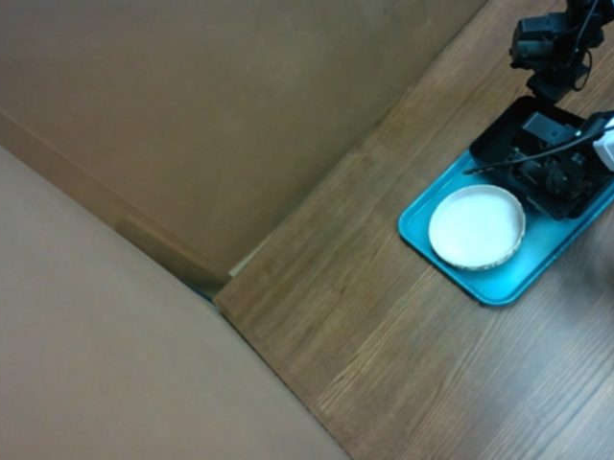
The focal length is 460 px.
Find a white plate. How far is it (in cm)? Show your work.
Location: (462, 222)
Opposite edges: (430, 226), (524, 226)
Span in the image = 524 - 430 = 94 px
Physical span ~ 18.2 cm
Distance from the camera = focal length * physical span / span in the image = 460 * 18.2 / 94 = 89.1 cm
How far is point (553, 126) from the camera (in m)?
0.67
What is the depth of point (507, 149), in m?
0.98
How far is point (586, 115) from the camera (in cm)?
98.4
